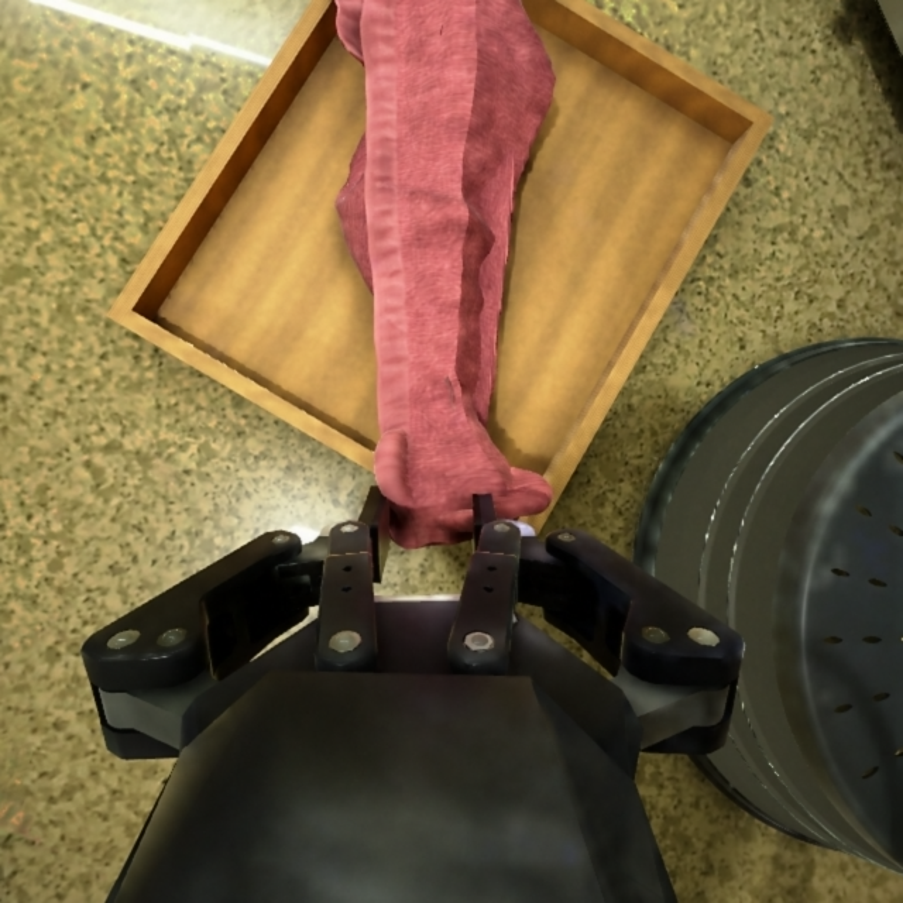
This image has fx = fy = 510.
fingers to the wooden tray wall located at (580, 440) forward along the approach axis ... 5 cm
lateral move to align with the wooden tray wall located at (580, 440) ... right 7 cm
